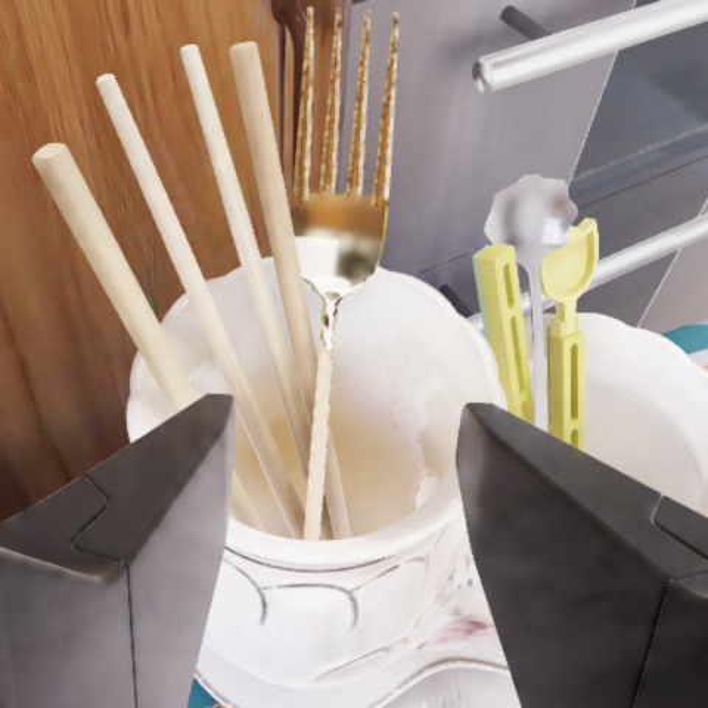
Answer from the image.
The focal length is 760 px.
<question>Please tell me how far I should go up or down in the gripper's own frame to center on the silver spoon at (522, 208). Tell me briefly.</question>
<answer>0.6 cm up relative to the gripper axis.</answer>
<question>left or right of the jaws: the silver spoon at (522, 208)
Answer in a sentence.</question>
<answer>For the silver spoon at (522, 208), it's right.</answer>
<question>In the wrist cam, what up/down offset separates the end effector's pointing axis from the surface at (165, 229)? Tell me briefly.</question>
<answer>Target offset 1.0 cm up.</answer>
